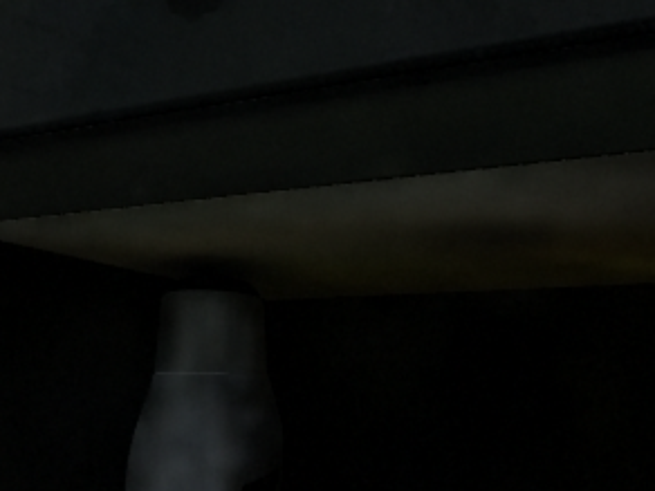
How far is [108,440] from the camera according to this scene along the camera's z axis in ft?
0.798

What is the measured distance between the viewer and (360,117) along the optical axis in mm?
153

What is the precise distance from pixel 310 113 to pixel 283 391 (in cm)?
22.3

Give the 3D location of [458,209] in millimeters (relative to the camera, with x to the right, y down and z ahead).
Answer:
(28, -7, 177)

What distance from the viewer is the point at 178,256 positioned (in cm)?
23.7

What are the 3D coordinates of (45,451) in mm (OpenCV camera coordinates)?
(-82, 60, 215)

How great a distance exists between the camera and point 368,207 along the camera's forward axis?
0.173 m

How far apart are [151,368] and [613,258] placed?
157 millimetres

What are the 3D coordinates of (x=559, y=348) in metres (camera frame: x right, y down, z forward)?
(0.093, 0.043, 0.321)

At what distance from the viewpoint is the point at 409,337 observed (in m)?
0.342

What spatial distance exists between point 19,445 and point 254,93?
119 millimetres

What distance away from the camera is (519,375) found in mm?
324

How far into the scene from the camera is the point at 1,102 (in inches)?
7.21

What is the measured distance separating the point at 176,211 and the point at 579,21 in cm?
8.9

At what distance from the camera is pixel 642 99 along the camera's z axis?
136 millimetres

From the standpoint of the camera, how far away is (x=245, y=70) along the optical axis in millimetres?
161
